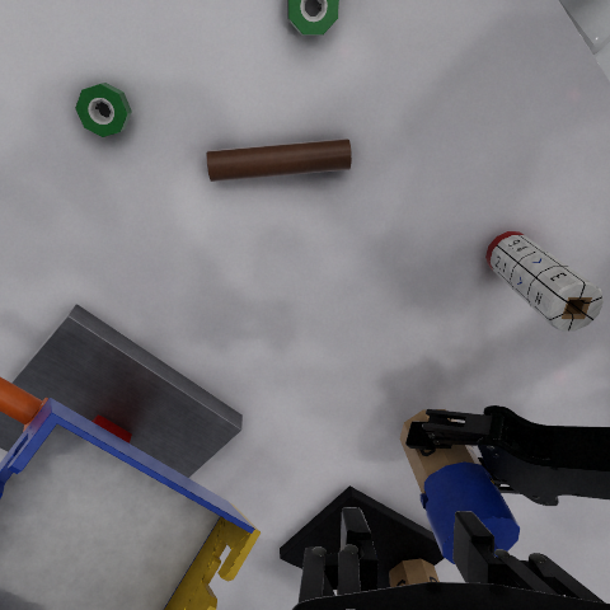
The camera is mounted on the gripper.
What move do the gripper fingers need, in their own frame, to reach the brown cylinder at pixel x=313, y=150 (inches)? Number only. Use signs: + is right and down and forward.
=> [-1.1, -6.6, 4.6]
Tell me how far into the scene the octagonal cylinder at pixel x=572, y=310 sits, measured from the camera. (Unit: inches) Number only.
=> 11.0
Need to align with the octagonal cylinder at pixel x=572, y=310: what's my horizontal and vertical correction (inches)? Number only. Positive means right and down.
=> [4.5, -3.0]
